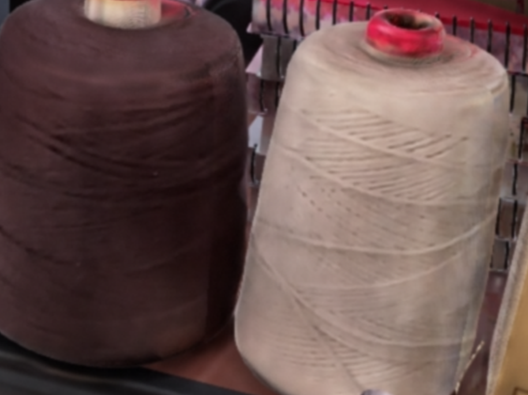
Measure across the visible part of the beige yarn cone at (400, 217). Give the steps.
Actual span: about 10.3 cm
Endpoints: (259, 191), (493, 235)
Span in the image = sqrt((493 - 259)^2 + (235 - 191)^2) = 238 px
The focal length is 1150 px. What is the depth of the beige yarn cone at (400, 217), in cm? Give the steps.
Depth = focal length * actual span / span in the image = 1150 * 10.3 / 238 = 49.8 cm
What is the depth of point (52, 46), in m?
0.498
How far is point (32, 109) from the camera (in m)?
0.501
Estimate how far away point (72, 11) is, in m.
0.525
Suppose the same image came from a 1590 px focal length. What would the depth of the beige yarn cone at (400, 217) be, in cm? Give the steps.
Depth = focal length * actual span / span in the image = 1590 * 10.3 / 238 = 68.8 cm
